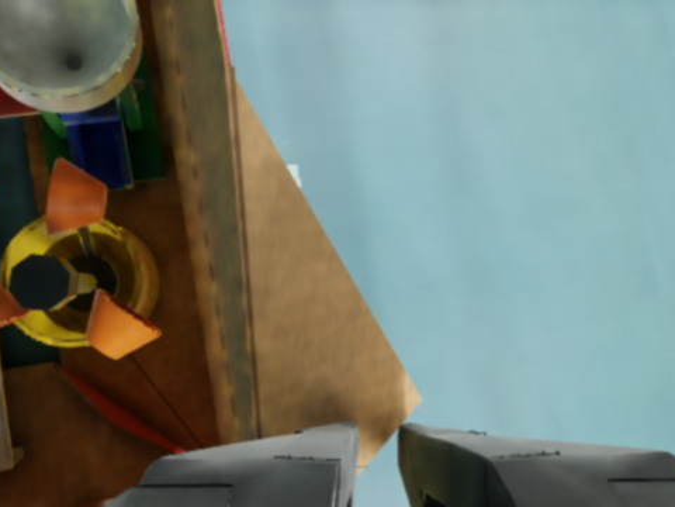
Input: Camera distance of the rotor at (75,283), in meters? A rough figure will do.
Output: Approximately 0.18 m.
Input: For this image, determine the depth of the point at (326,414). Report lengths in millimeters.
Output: 154 mm.
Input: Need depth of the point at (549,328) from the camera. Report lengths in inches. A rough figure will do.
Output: Estimated at 13 in.
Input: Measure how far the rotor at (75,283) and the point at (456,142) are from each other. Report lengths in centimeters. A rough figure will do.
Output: I get 21 cm.
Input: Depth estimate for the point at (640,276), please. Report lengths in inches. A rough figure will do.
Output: 14 in, roughly.
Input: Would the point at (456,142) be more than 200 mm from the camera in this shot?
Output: Yes
